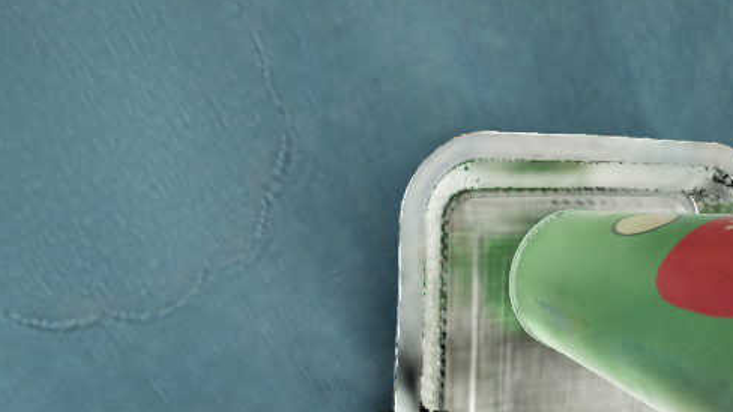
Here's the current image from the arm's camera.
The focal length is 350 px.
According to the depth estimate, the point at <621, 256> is 4.3 inches from the camera.
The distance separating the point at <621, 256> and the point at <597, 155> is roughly 2.4 inches.
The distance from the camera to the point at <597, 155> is 5.9 inches.
